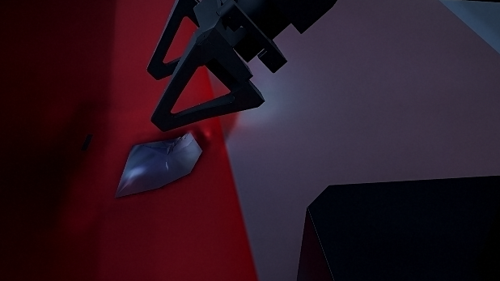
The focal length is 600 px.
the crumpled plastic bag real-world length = 0.8 feet
